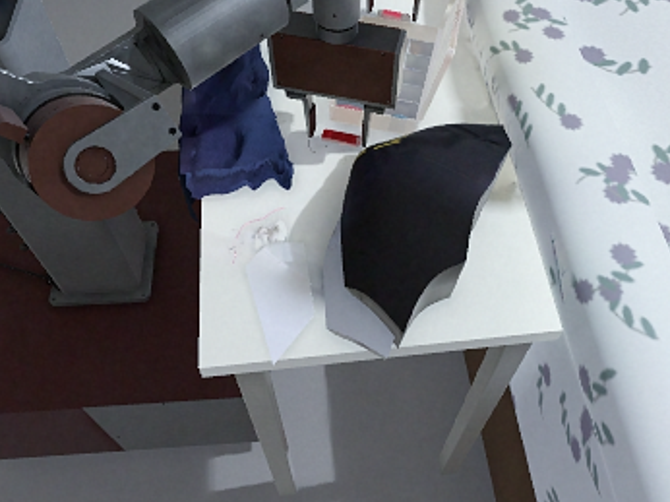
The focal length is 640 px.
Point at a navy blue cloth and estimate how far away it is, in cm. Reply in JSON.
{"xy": [239, 130], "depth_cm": 85.0}
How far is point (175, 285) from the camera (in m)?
1.217
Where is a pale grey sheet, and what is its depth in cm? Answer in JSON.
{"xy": [339, 305], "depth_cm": 70.0}
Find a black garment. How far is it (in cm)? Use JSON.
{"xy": [399, 188], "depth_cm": 70.3}
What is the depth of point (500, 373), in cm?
88.6
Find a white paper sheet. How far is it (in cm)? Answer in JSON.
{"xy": [274, 295], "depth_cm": 72.3}
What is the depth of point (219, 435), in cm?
126.1
